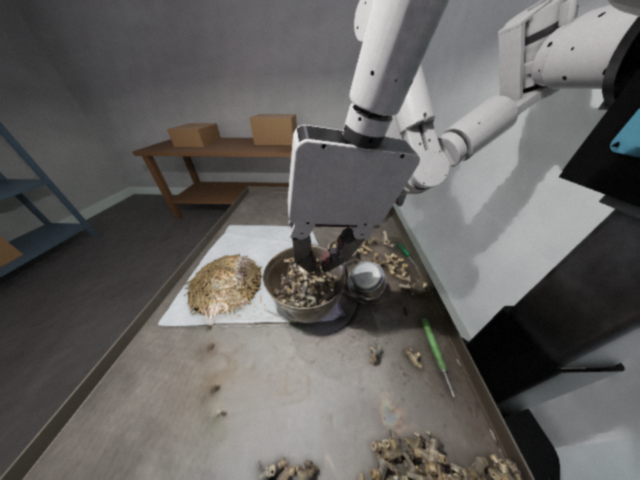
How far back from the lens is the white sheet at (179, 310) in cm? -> roughly 52.0 cm
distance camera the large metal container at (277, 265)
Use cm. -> roughly 53.3 cm
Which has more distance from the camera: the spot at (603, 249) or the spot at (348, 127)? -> the spot at (603, 249)
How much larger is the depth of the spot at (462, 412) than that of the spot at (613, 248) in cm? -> roughly 6.0 cm
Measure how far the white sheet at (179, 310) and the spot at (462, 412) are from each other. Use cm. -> roughly 66.8 cm
